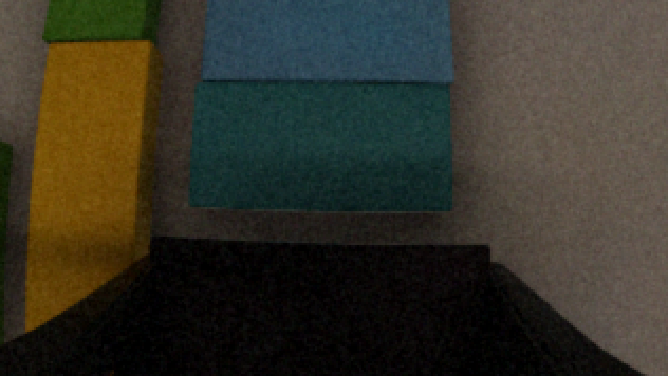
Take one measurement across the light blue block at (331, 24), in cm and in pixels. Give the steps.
Physical size ~ 6.2 cm
Opposite edges: (205, 22), (449, 26)
Size in the image = sqrt((449 - 205)**2 + (26 - 22)**2) = 244 px
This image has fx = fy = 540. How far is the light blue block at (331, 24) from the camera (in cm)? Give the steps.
Distance from the camera = focal length * physical size / size in the image = 540 * 6.2 / 244 = 13.7 cm
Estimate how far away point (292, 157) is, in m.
0.13
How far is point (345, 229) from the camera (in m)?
0.14
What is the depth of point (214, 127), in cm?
12.8
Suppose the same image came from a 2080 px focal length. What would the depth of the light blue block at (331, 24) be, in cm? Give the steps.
Distance from the camera = focal length * physical size / size in the image = 2080 * 6.2 / 244 = 52.9 cm
